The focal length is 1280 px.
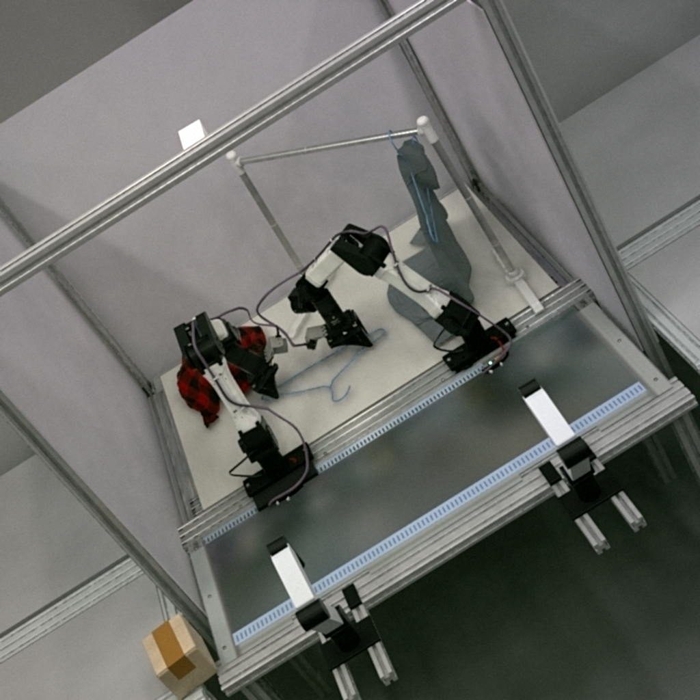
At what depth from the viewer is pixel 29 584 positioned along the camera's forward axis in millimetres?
3506

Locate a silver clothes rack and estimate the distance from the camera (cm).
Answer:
(512, 279), 342.9 cm

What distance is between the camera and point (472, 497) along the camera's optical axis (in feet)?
9.631

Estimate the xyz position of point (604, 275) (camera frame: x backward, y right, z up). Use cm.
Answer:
(-300.2, 59.8, 17.4)

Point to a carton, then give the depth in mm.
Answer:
[180, 657], 2855 mm

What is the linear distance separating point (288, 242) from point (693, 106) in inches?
48.20

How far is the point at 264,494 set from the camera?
3283 mm

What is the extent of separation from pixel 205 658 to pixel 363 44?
54.89 inches

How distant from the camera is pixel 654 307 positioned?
10.203 ft

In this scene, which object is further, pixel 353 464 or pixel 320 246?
pixel 320 246

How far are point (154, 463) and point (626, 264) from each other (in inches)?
54.84

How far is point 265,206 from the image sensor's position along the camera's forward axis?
3.636 meters

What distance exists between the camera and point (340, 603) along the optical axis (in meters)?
2.895

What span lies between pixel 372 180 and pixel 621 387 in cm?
123.2

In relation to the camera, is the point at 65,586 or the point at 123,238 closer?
the point at 65,586

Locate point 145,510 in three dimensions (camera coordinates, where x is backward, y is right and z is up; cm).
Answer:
(-318.1, -51.0, -39.9)

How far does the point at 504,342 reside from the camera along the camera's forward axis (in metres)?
3.287

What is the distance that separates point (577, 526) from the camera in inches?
147.97

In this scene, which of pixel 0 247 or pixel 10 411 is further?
pixel 0 247
